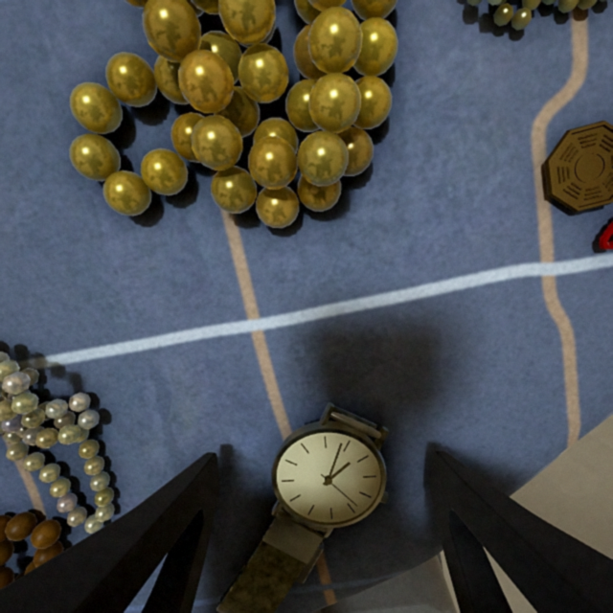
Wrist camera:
Query: Relative to my gripper, is the point at 509,142 on the left or the right? Tell me briefly.
Result: Measured against the claw, the point at 509,142 lies right.
Query: Looking at the gripper, is the point at 143,268 off to its left or its right? Tell me briefly.
Result: Compared with the jaws, the point at 143,268 is off to the left.
Query: Determine the axial distance between the fingertips and the small bead necklace at 519,20. Tell me briefly.
Result: The axial distance from the jaws to the small bead necklace at 519,20 is 1.8 cm.
